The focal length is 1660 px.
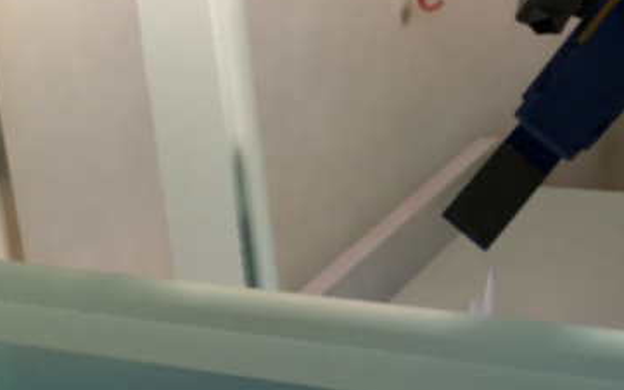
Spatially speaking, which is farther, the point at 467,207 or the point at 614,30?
the point at 467,207

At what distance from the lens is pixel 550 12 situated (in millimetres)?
773

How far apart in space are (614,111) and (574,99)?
11.9 cm

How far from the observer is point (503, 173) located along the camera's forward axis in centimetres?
79.0

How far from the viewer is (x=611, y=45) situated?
71.6 cm

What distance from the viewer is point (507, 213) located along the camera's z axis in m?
0.781

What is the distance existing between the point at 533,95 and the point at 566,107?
0.123m

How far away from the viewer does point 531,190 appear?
0.790m

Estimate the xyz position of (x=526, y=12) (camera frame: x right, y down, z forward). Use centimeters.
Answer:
(10.1, -8.6, 78.2)

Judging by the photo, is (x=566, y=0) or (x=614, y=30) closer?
(x=614, y=30)

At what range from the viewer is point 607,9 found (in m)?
0.759

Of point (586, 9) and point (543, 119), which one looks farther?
point (586, 9)

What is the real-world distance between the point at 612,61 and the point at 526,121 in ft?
0.173

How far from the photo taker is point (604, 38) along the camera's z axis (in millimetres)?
717

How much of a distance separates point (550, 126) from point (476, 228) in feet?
0.309

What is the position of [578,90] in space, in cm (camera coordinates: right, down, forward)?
(11.3, -4.4, 70.3)

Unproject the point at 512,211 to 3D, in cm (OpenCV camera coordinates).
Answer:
(9.4, 0.8, 78.2)

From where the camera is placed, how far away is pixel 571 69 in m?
0.706

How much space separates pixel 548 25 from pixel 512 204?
3.38 inches

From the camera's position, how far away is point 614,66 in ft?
2.337
